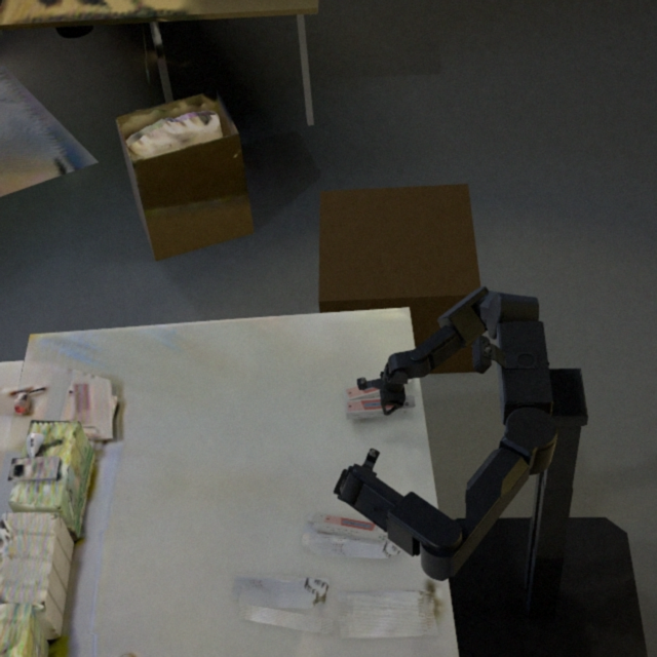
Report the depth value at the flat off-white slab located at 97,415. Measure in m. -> 3.44 m
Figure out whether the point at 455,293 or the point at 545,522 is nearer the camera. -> The point at 545,522
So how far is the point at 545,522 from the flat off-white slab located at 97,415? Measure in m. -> 1.34 m
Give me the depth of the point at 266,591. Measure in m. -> 2.96 m
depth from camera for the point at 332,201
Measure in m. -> 4.65 m
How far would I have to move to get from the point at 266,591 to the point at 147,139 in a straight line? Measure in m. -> 2.43 m
